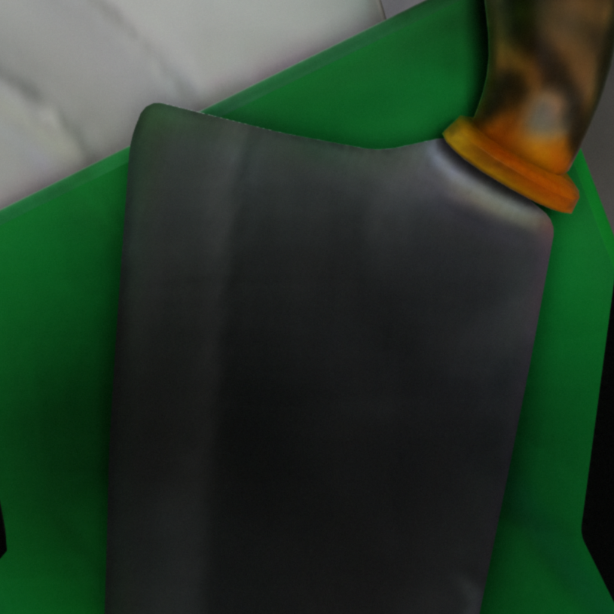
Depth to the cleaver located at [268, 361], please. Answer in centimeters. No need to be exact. The cleaver located at [268, 361] lies at roughly 18 centimeters from the camera.
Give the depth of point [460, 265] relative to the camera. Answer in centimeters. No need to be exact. The scene depth at point [460, 265] is 17 centimeters.
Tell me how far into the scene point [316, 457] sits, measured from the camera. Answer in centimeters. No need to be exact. In camera coordinates, point [316, 457] has a depth of 18 centimeters.
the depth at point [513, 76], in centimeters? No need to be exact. The z-distance from the camera to point [513, 76] is 14 centimeters.
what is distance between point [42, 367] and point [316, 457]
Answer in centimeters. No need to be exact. distance from point [42, 367] to point [316, 457] is roughly 6 centimeters
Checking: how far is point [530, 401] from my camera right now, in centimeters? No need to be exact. The range from the camera to point [530, 401] is 18 centimeters.
